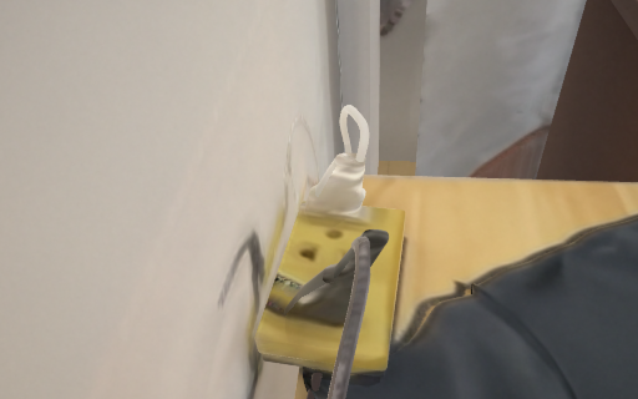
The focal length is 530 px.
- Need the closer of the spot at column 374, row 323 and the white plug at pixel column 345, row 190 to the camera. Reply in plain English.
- Checking the spot at column 374, row 323 against the white plug at pixel column 345, row 190, the one with less depth is the spot at column 374, row 323.
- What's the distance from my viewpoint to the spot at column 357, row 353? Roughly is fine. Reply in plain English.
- The distance between the lens and the spot at column 357, row 353 is 0.23 m.
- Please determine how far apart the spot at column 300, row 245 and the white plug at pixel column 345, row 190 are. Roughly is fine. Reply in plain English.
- The distance from the spot at column 300, row 245 to the white plug at pixel column 345, row 190 is 0.04 m.
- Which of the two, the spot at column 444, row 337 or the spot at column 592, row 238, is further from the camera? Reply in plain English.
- In terms of distance to the camera, between the spot at column 444, row 337 and the spot at column 592, row 238 the larger belongs to the spot at column 592, row 238.
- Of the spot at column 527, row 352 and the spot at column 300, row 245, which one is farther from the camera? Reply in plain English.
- Of the spot at column 300, row 245 and the spot at column 527, row 352, the camera is farther from the spot at column 300, row 245.
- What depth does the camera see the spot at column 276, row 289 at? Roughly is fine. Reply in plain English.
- From the look of it, the spot at column 276, row 289 is 0.26 m from the camera.
